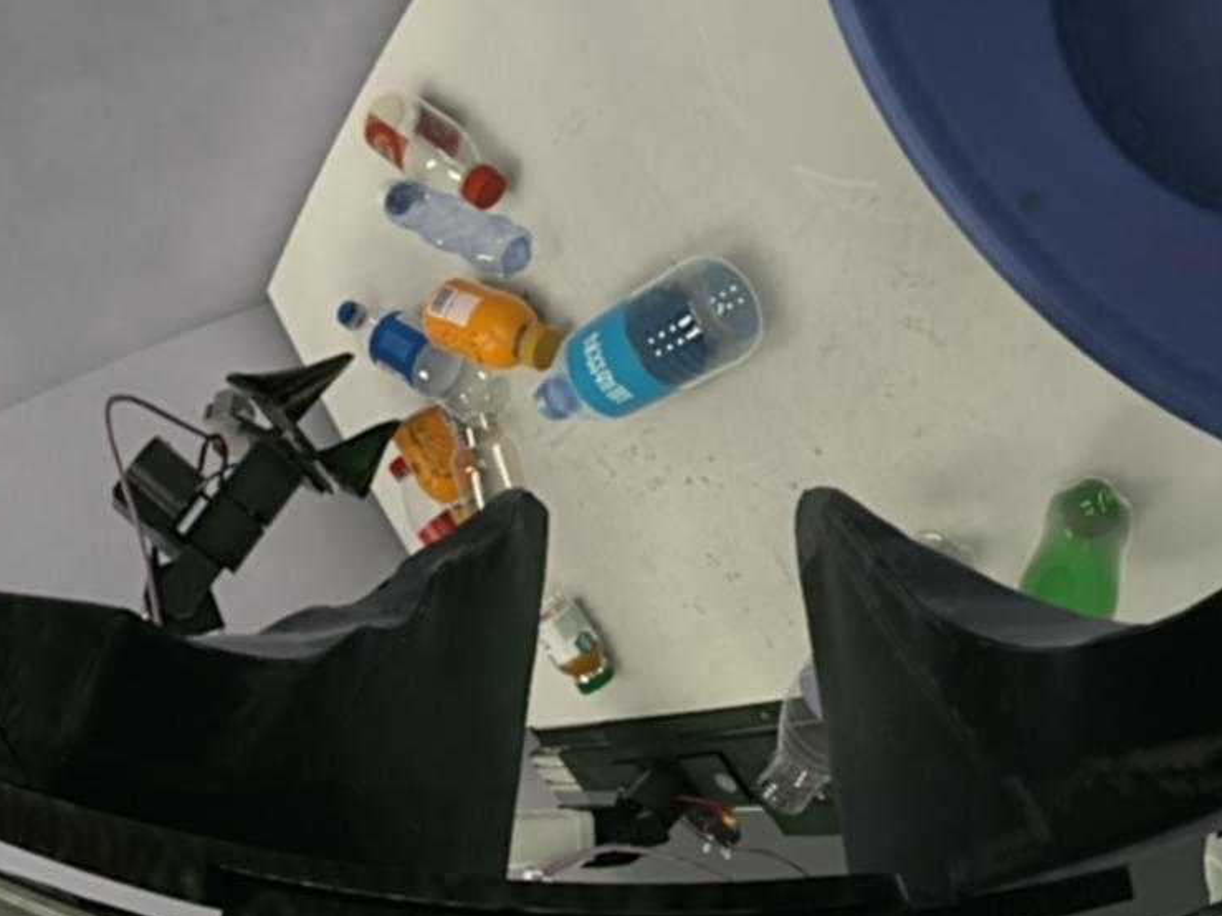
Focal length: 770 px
Question: Which is farther out, the clear plastic bottle @ (x=650, y=367) or the drink container @ (x=442, y=139)?
A) the drink container B) the clear plastic bottle
Answer: A

Question: the orange plastic bottle @ (x=453, y=311) how wide
A) 2.4 inches B) 1.3 inches
Answer: A

Question: please estimate depth for the orange plastic bottle @ (x=453, y=311)
A) 34.5 inches B) 24.0 inches
Answer: B

Question: Would the clear plastic bottle @ (x=650, y=367) make it through a 7 inches-wide passage?
A) Yes B) No
Answer: A

